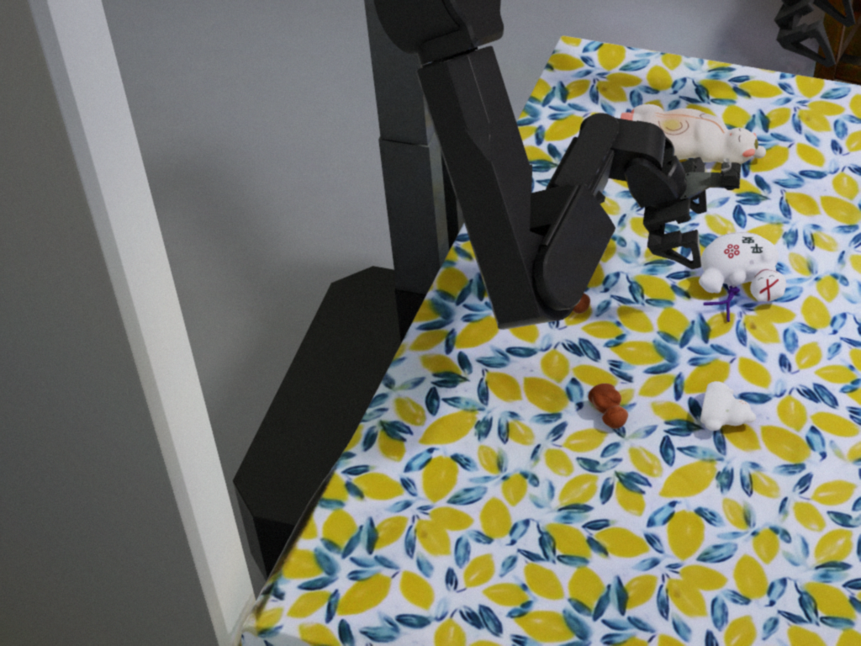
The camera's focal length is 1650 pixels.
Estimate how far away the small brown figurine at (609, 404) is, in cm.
220.0
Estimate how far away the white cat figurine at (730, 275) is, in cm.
232.6
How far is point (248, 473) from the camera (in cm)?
277.8
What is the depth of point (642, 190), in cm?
216.7
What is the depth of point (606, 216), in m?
2.055
